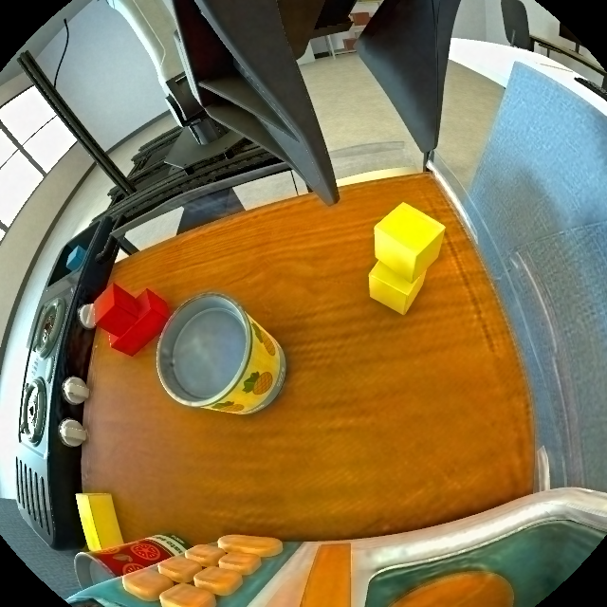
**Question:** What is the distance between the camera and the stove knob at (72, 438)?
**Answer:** roughly 173 mm

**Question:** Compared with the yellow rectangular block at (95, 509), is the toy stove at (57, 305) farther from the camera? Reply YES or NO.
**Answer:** YES

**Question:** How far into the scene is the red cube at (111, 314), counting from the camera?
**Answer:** roughly 174 mm

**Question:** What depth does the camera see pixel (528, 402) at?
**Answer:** roughly 118 mm

